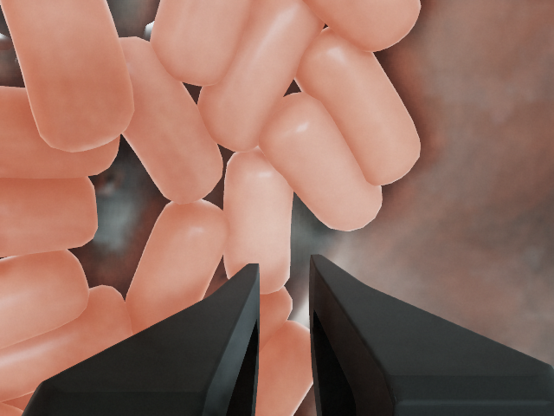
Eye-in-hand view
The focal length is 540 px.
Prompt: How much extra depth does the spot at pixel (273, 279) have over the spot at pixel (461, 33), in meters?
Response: about 0.022 m

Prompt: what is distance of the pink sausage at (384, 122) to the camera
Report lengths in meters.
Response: about 0.126 m

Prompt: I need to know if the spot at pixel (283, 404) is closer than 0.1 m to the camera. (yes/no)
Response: no

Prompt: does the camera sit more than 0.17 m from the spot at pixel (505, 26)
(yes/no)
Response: no

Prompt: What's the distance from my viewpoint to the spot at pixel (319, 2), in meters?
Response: about 0.112 m

